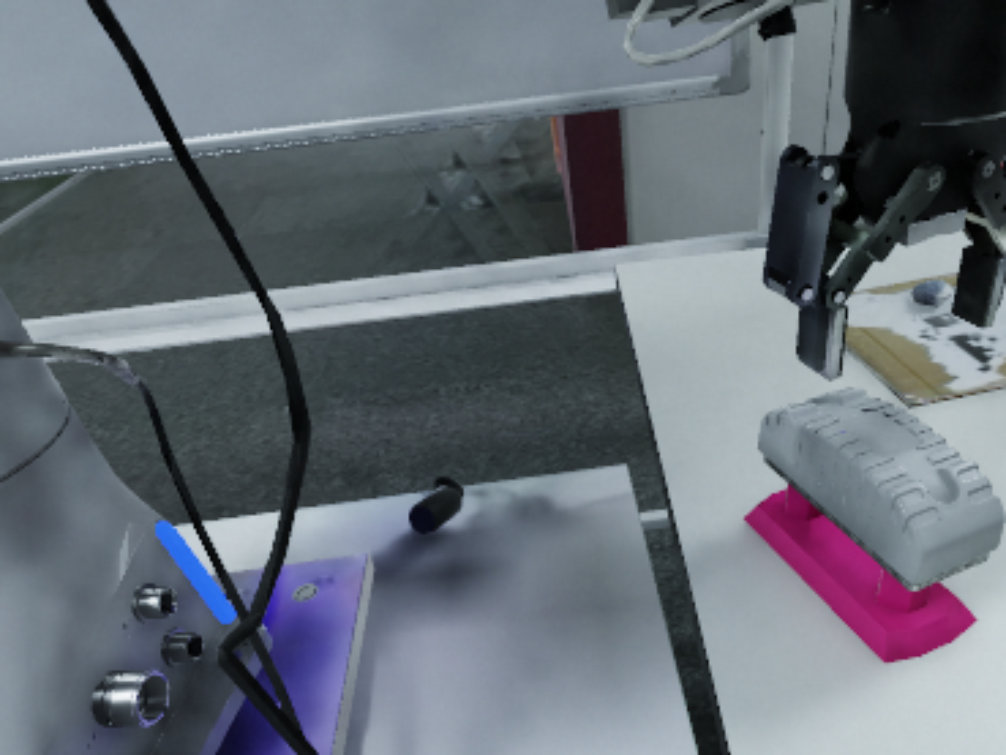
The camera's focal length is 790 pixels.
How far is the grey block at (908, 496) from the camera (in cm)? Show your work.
Actual span ≈ 13.0 cm
Edges: (800, 401), (981, 561)
Apparent span = √((981 - 800)² + (561 - 401)²) = 242 px
Depth = focal length · actual span / apparent span = 790 · 13.0 / 242 = 42.4 cm
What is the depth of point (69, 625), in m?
0.316
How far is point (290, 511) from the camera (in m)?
0.327
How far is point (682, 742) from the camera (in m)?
0.382
